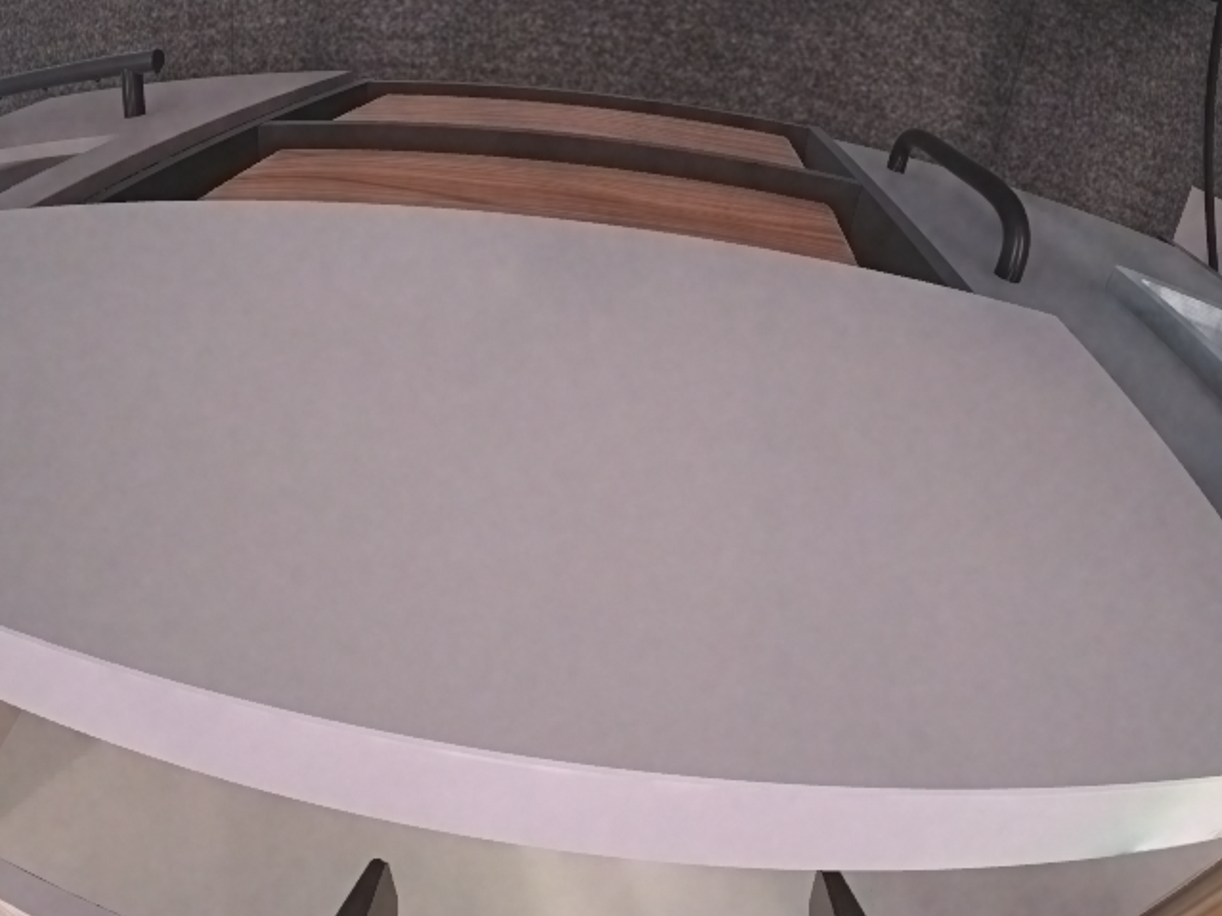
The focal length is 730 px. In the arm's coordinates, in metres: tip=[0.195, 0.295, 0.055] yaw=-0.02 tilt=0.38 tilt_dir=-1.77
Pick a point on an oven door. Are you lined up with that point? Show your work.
Oven door: pixel (46, 148)
Going straight down, the gripper lands at: (629, 585)
Offset right in the image ≈ -0.335 m
Offset up in the image ≈ 0.094 m
Image right, in the arm's axes = (cos(yaw), sin(yaw)) = (cos(-0.02), sin(-0.02)) = (1.000, -0.020)
Image up, in the arm's axes = (-sin(yaw), cos(yaw)) = (0.020, 1.000)
Move = offset right × image right + offset up × image up = -0.335 × (1.000, -0.020) + 0.094 × (0.020, 1.000) = (-0.333, 0.101) m
Goal = tip + move = (0.195, 0.295) + (-0.333, 0.101) = (-0.138, 0.396) m
Length of the move = √((-0.333)² + 0.101²) = 0.348 m
Lined up (within 0.02 m)? 0.348 ≥ 0.02, so no
